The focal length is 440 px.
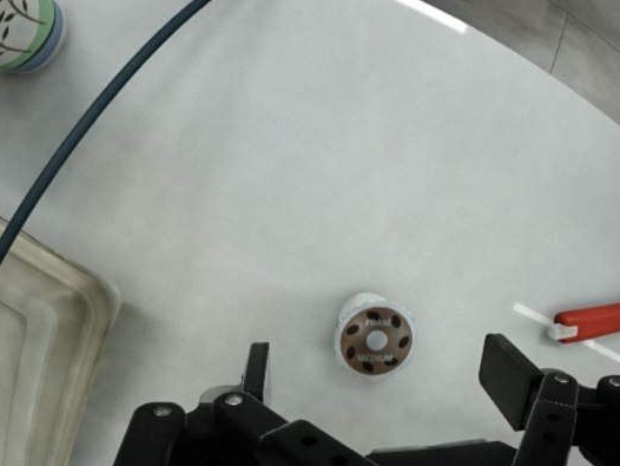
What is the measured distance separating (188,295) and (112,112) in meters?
0.138

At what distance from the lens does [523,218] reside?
0.288 m

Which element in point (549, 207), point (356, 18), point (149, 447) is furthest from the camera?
point (549, 207)

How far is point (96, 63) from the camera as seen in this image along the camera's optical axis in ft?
0.868

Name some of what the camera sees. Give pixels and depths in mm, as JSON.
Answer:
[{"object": "coffee pod", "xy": [378, 337], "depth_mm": 250}]

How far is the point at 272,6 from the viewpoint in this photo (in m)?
0.264

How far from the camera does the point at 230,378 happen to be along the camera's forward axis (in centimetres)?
29.7

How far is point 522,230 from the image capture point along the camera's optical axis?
0.950 ft

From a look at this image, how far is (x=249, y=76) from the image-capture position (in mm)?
270

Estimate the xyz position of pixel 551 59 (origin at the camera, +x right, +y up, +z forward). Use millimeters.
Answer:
(720, 528, 1103)

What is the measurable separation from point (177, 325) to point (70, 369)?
8.3cm

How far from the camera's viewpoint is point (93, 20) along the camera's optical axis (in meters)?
0.260

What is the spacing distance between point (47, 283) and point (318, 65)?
216mm

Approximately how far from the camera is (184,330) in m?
0.291

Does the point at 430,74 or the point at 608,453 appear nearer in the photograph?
the point at 608,453

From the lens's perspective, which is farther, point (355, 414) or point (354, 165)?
point (355, 414)

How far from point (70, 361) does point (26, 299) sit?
52 millimetres

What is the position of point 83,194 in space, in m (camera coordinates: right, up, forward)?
(-0.158, 0.030, 0.276)
